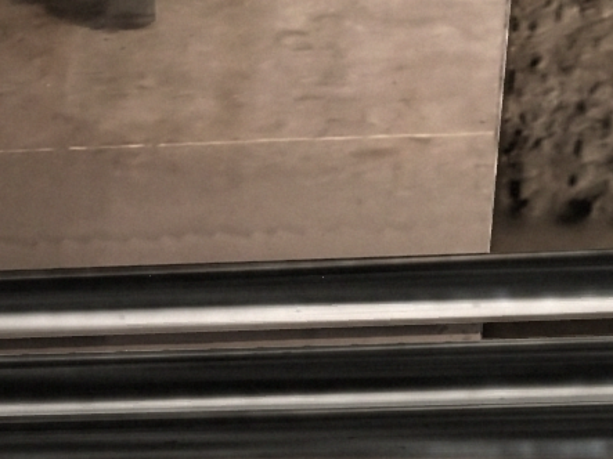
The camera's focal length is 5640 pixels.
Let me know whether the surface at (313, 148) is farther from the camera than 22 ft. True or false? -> false
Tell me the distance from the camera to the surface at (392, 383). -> It's about 13.9 ft away.
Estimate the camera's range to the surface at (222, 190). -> Looks like 14.5 ft.
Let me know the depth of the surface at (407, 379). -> It's roughly 13.9 ft from the lens.
